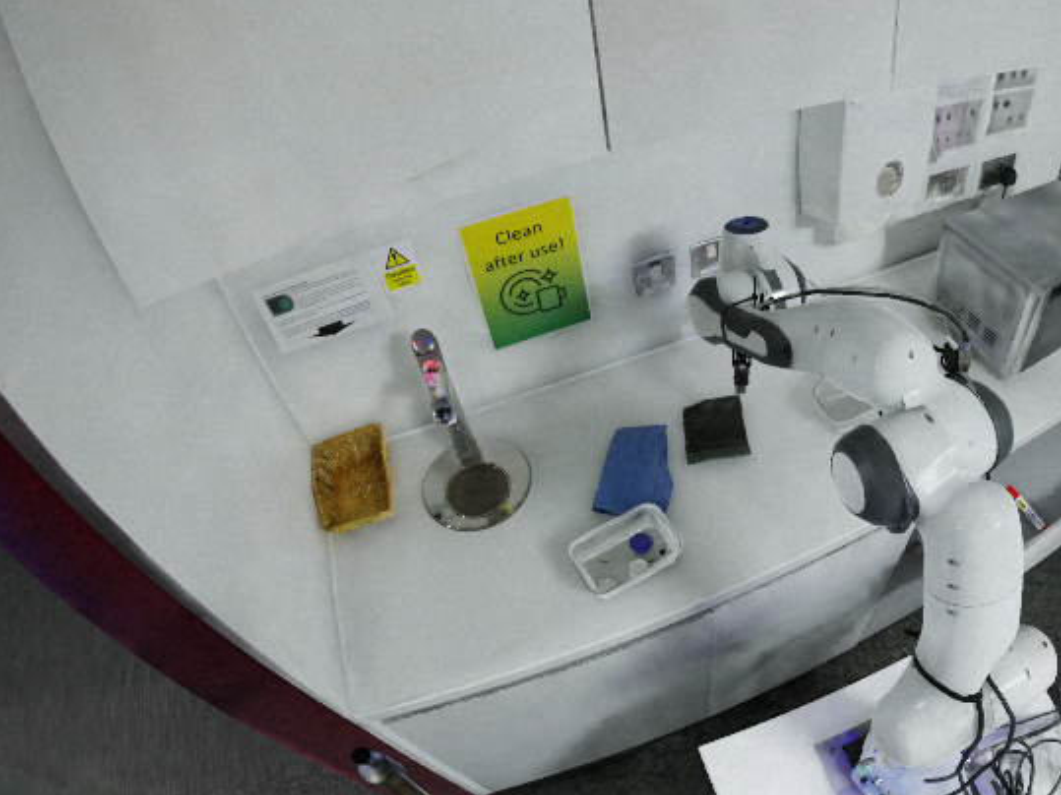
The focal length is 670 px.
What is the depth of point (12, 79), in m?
0.44
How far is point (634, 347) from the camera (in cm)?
142.9
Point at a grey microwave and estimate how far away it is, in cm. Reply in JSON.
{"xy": [1054, 274], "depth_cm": 112.5}
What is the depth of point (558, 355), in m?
1.36
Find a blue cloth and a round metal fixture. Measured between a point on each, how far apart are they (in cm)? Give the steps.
Blue cloth: pixel (642, 475), depth ≈ 119.0 cm
Round metal fixture: pixel (487, 489), depth ≈ 121.1 cm
Gap in the image plane ≈ 29.3 cm
Depth gap = 121.1 - 119.0 = 2.1 cm
Distance = sqrt(gap in the image plane^2 + depth gap^2) = sqrt(29.3^2 + 2.1^2) = 29.4 cm
